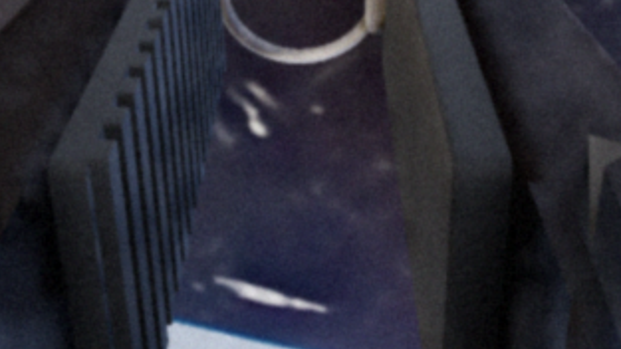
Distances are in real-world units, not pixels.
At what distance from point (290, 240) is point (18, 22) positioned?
0.103m

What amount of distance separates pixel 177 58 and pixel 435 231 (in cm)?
2.8

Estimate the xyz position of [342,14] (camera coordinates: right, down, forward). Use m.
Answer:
(0.005, -0.023, 0.149)

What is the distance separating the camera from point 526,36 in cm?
6.4

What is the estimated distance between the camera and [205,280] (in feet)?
0.562

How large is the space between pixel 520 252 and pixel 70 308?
0.081 feet

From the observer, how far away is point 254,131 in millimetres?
158

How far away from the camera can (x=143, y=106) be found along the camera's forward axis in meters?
0.065

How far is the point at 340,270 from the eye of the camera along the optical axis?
0.170 metres

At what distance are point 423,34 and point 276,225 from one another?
101mm

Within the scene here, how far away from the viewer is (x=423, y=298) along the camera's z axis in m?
0.068

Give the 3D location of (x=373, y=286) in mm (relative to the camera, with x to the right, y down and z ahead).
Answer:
(11, 19, 172)

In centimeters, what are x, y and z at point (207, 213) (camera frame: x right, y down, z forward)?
(-1.7, 0.6, 16.5)

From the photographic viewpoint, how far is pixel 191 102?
8.5cm

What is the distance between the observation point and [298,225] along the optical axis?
0.545ft

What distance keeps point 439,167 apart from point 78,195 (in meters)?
0.020

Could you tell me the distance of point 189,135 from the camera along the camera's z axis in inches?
3.32
